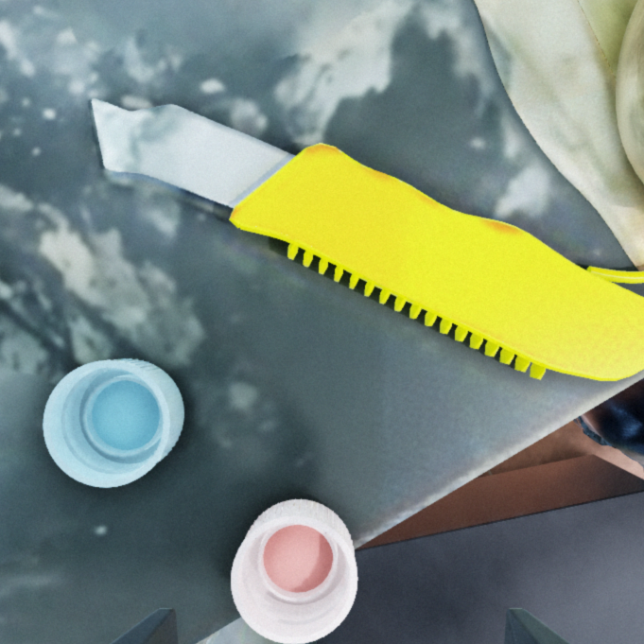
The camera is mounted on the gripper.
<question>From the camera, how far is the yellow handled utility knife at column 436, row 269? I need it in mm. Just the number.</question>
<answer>140</answer>
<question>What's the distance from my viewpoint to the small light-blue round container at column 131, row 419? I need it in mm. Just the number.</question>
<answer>151</answer>
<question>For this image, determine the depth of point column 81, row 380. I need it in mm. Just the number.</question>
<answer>143</answer>
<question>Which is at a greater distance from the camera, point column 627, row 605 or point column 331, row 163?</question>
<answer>point column 627, row 605</answer>
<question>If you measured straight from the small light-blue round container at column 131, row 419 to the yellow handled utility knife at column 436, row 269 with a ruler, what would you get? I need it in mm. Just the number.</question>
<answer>91</answer>
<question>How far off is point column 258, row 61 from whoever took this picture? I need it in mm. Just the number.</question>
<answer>154</answer>
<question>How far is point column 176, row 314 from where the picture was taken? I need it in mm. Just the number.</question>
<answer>155</answer>
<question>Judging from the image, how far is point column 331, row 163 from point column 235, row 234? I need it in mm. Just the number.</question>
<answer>34</answer>
